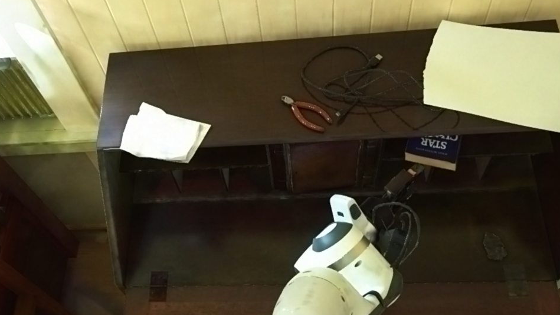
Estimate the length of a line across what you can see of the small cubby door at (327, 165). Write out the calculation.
Real span ~ 15.1 cm
Endpoints: (290, 168), (356, 163)
Span in pixels = sqrt((356 - 290)**2 + (168 - 163)**2) = 66 px
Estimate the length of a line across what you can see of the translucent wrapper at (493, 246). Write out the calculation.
Real span ~ 6.9 cm
Endpoints: (487, 232), (500, 260)
Span in pixels = sqrt((500 - 487)**2 + (260 - 232)**2) = 31 px
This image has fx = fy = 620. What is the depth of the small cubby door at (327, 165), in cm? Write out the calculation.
Depth = focal length * real span / span in pixels = 620 * 15.1 / 66 = 141.8 cm
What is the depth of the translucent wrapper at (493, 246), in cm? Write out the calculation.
Depth = focal length * real span / span in pixels = 620 * 6.9 / 31 = 138.0 cm
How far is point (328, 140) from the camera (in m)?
1.288
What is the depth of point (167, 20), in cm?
141.4
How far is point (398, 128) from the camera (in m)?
1.269
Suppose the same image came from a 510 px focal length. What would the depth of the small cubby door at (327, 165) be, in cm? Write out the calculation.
Depth = focal length * real span / span in pixels = 510 * 15.1 / 66 = 116.7 cm
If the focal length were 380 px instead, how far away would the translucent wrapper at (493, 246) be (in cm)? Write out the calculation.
Depth = focal length * real span / span in pixels = 380 * 6.9 / 31 = 84.6 cm
